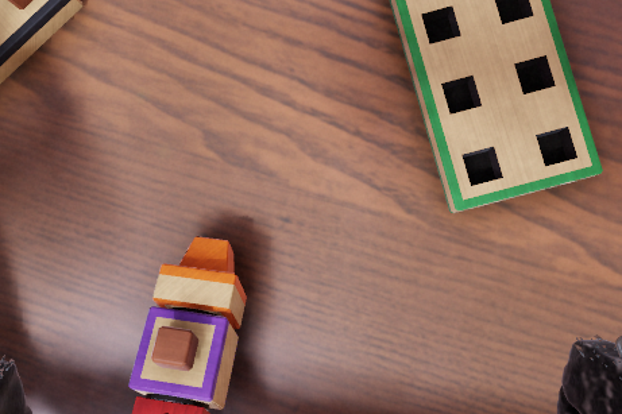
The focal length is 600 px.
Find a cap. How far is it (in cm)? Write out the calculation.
Pixel: (189, 285)
Opposite edges: (162, 264), (242, 288)
Span in pixels = √((242 − 162)² + (288 − 264)²) = 84 px
Actual span ≈ 3.4 cm
Depth = focal length × actual span / span in pixels = 600 × 3.4 / 84 = 24.3 cm
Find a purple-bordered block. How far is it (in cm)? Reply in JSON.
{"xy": [167, 351], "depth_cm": 21.4}
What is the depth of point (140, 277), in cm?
27.3
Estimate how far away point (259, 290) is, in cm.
27.0
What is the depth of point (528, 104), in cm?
25.3
